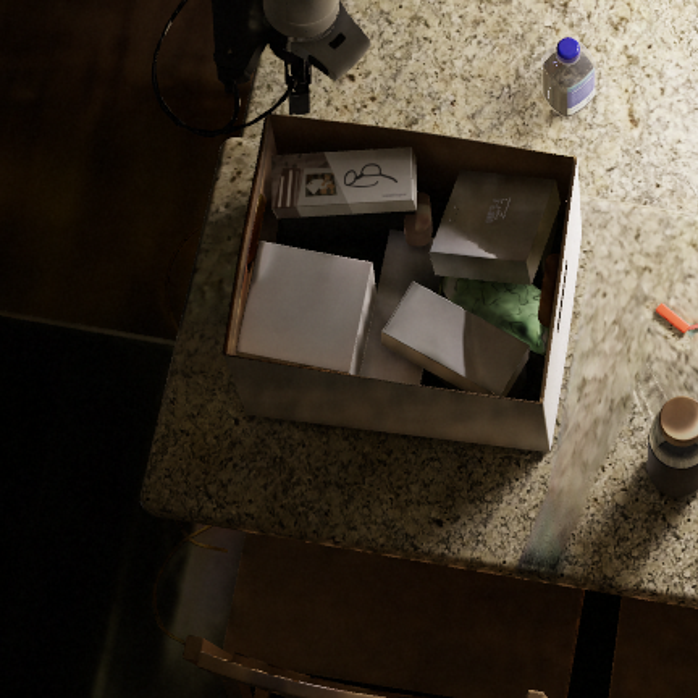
What would you say the width of the carton at column 521, row 215 is?

13 centimeters

Give the 3D distance separating the white carton at column 461, row 340 and the carton at column 521, row 215.

18 centimeters

In this picture, how far from the camera is the white carton at column 461, row 340?

440 centimeters

